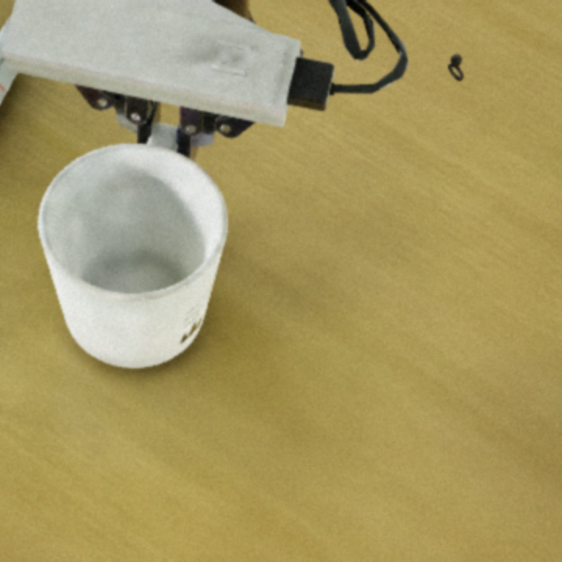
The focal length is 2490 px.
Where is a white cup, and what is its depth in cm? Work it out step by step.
Pixel: (150, 275)
Edge pixels: (98, 149), (182, 349)
Size in pixels = √((182 - 98)² + (349 - 149)²) = 217 px
Real size ≈ 11.4 cm
Depth = focal length · real size / size in pixels = 2490 · 11.4 / 217 = 130.8 cm
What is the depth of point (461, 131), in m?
1.399
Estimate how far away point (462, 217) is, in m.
1.366
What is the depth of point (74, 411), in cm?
129.8
